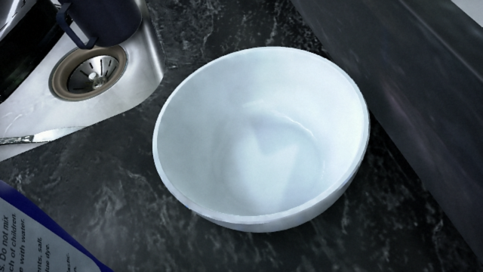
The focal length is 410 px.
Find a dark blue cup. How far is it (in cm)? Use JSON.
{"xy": [95, 21], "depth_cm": 56.1}
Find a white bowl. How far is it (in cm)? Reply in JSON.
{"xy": [266, 128], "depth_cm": 27.4}
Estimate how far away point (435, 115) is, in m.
0.192
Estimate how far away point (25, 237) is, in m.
0.151
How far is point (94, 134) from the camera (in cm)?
31.2
